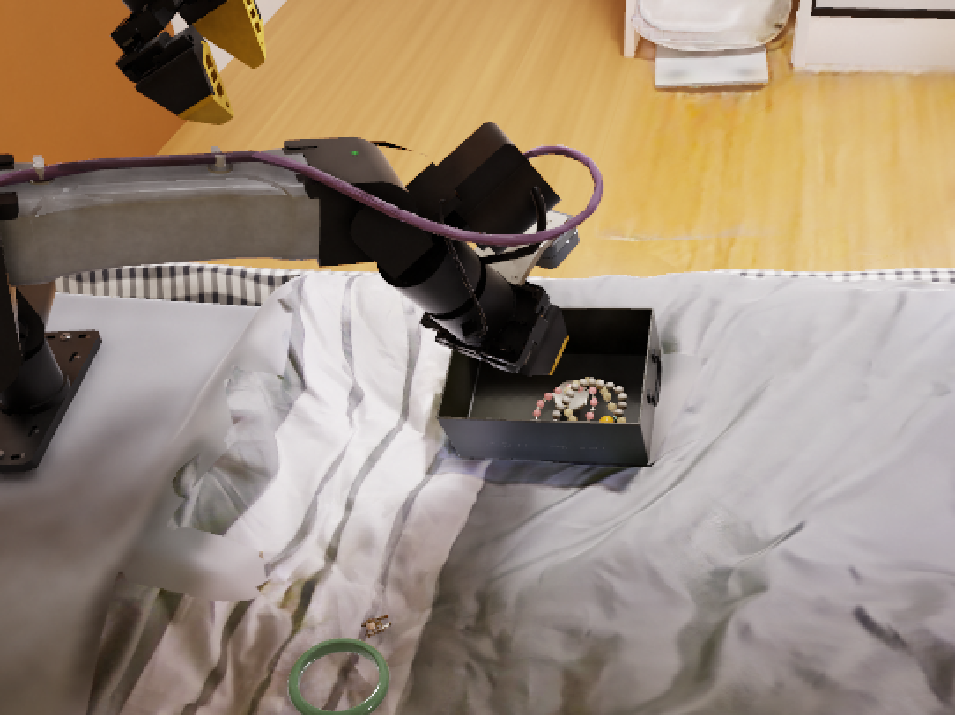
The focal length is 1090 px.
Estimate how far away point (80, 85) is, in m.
2.333
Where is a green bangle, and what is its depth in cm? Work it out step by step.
Position in the image: (293, 684)
Edges: (287, 681), (388, 681)
Span in pixels = 388 - 287 = 101 px
Real span ≈ 7.5 cm
Depth = focal length * real span / span in pixels = 1090 * 7.5 / 101 = 80.9 cm
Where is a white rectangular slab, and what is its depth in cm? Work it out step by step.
Position in the image: (707, 76)
Edges: (655, 66), (766, 66)
Span in pixels = 766 - 655 = 111 px
Real span ≈ 27.2 cm
Depth = focal length * real span / span in pixels = 1090 * 27.2 / 111 = 267.1 cm
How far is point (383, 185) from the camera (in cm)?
67.6
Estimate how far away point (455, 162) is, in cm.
72.9
